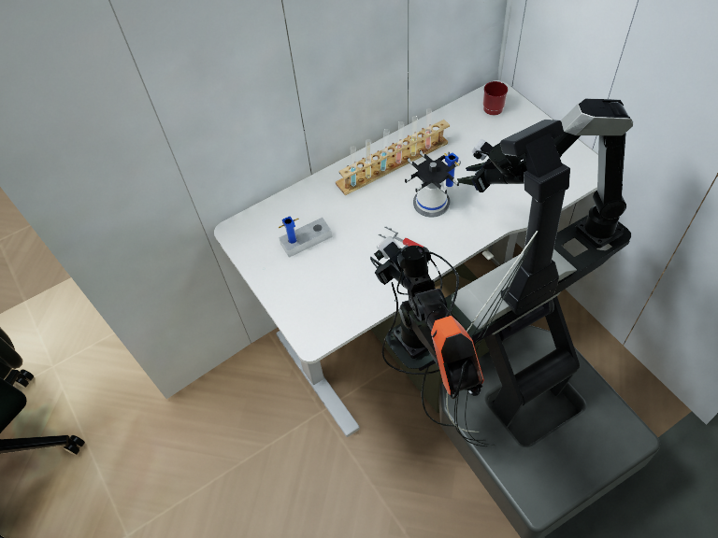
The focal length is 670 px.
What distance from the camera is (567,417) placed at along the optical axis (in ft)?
7.418

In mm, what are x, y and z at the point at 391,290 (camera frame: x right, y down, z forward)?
(94, 64, 1931)

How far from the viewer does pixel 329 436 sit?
2.477 m

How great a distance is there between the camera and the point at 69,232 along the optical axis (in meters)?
1.784

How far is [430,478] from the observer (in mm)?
2365

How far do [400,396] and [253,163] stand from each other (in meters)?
1.076

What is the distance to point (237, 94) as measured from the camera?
5.953 feet

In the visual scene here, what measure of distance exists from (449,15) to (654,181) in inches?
32.05

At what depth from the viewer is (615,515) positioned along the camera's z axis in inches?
88.90

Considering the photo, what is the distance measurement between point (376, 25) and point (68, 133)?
2.963 feet

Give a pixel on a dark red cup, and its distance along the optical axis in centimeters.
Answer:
[495, 97], 225.2 centimeters

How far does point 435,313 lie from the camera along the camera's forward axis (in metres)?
1.478

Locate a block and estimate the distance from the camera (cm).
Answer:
(308,236), 201.9 cm

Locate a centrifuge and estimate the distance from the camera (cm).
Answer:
(429, 193), 202.2 cm

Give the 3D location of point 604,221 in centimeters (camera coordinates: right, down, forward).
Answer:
(69.5, -13.4, 188.7)

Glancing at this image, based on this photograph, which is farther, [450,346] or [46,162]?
[46,162]

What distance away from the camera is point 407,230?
205.5 centimetres

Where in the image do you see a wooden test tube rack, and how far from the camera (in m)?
[392, 160], 2.211 m

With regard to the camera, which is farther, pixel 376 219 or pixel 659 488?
pixel 659 488

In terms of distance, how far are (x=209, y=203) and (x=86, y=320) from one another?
1147 millimetres

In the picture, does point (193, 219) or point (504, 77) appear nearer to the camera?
point (193, 219)
